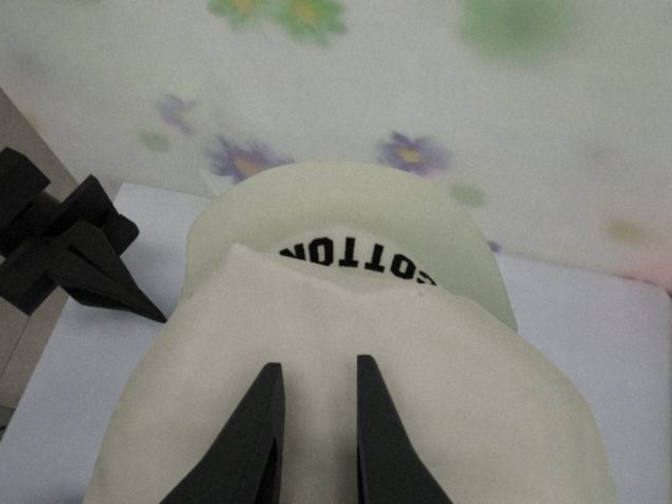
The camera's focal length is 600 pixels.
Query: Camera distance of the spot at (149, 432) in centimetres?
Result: 14.5
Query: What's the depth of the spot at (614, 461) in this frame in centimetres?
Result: 51.7
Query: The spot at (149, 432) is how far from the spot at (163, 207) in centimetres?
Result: 53.7
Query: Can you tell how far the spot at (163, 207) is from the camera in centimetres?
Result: 65.4
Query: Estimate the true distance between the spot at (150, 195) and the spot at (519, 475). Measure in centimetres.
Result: 58.9
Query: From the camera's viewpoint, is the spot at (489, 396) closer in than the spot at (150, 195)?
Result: yes
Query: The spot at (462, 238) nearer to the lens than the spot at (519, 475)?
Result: no
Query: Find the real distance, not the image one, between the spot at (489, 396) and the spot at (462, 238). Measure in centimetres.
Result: 15.6
